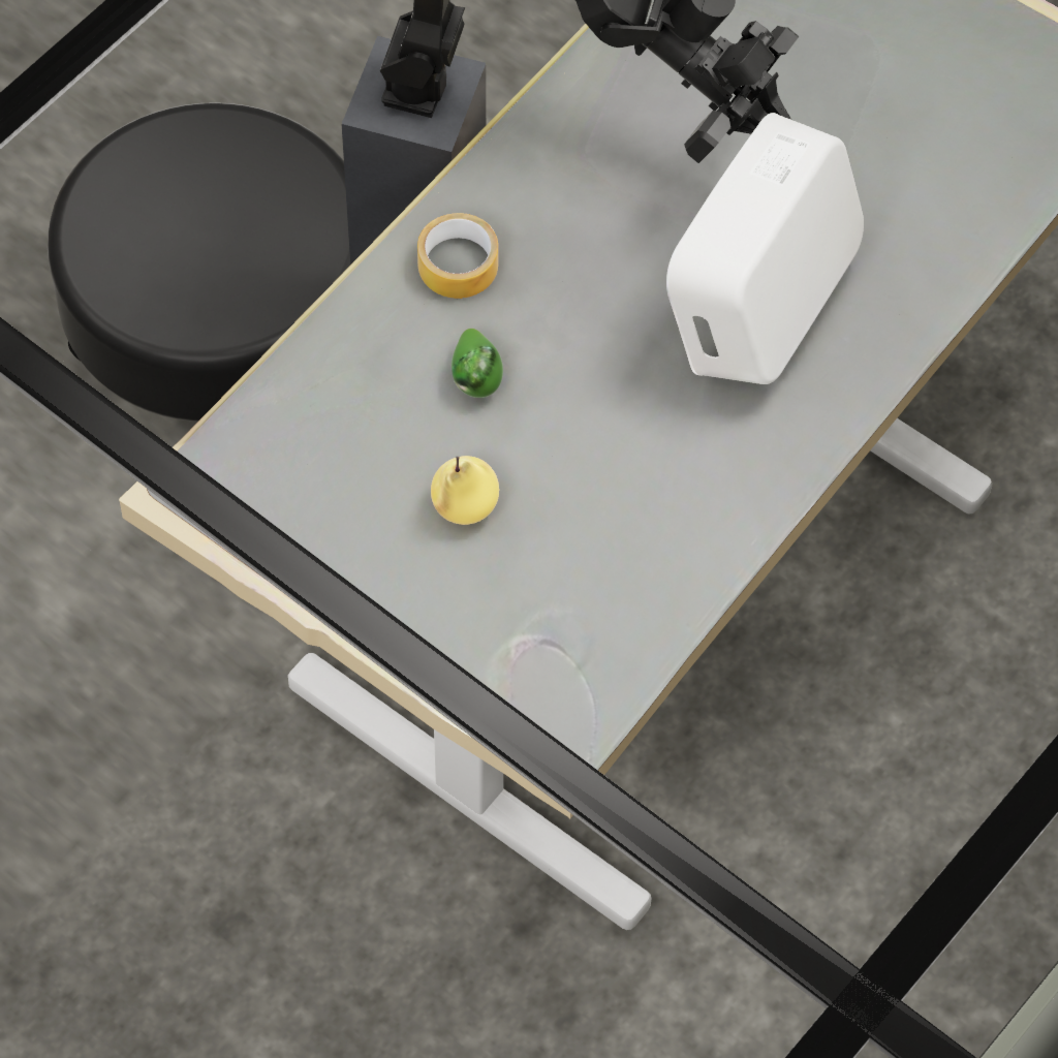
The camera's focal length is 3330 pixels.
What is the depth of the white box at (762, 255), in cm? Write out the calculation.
Real span ≈ 31.0 cm
Edge pixels: (691, 369), (837, 137)
Apparent span = √((837 - 691)² + (369 - 137)²) = 274 px
Distance from the camera = focal length × real span / apparent span = 3330 × 31.0 / 274 = 376.8 cm
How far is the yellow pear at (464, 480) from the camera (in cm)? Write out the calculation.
Real span ≈ 7.7 cm
Edge pixels: (464, 455), (464, 524)
Apparent span = 524 - 455 = 69 px
Distance from the camera = focal length × real span / apparent span = 3330 × 7.7 / 69 = 371.6 cm
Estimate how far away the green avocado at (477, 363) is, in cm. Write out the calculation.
Real span ≈ 5.7 cm
Edge pixels: (451, 363), (501, 363)
Apparent span = 501 - 451 = 50 px
Distance from the camera = focal length × real span / apparent span = 3330 × 5.7 / 50 = 379.6 cm
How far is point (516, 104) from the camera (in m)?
4.054
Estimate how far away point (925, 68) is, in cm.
408.8
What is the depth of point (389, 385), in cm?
385.6
